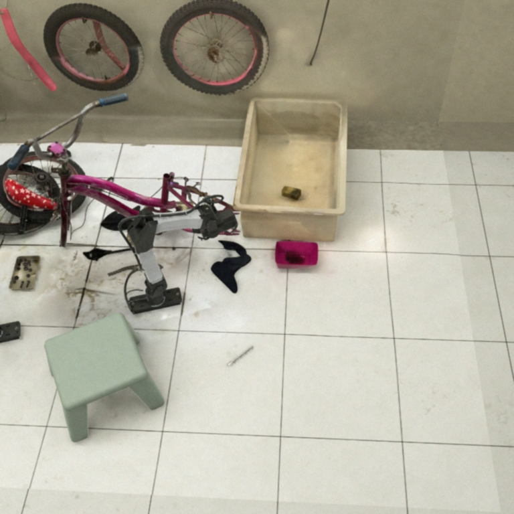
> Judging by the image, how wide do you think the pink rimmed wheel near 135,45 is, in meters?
0.44
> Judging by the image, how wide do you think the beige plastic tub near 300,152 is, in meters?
0.44
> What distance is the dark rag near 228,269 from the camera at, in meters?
2.73
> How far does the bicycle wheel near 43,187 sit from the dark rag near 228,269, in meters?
0.90
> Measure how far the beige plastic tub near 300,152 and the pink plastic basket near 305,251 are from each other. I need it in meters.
0.60
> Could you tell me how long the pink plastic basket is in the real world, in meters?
0.17
